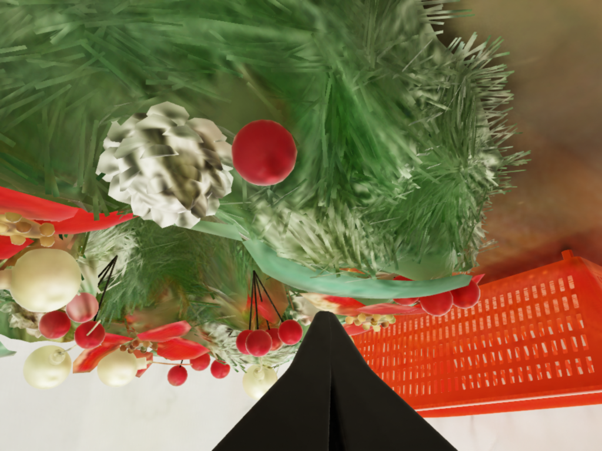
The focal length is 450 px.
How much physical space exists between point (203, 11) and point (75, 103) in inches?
1.63

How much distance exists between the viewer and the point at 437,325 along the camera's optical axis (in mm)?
425

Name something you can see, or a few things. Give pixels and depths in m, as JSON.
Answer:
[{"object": "frosted pinecone", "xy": [145, 169], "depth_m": 0.120}, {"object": "berry", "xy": [273, 152], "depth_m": 0.111}, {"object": "berries", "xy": [257, 338], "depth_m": 0.228}, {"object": "red flower", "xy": [177, 345], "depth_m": 0.269}, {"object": "gold ball", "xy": [40, 271], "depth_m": 0.153}]

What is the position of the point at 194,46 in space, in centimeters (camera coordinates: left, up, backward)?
(2.9, 4.8, -12.0)

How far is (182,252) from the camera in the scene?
272 millimetres

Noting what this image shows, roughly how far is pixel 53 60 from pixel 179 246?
0.168 m

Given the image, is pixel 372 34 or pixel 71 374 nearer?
pixel 372 34

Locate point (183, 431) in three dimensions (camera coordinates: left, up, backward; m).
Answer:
(0.108, -0.190, -0.412)

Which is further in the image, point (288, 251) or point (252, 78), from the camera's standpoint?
point (288, 251)

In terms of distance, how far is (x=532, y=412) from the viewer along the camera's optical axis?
0.555 metres

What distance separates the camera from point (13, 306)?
9.27 inches

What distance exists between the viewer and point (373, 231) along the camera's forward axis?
0.161 m

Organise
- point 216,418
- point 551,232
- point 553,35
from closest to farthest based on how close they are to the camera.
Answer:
point 553,35 < point 551,232 < point 216,418

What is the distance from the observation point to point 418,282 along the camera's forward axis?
0.170 meters

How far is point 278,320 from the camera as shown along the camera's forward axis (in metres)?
0.267

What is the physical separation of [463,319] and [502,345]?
4.7 centimetres

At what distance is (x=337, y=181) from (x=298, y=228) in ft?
0.063

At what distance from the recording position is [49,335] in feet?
0.693
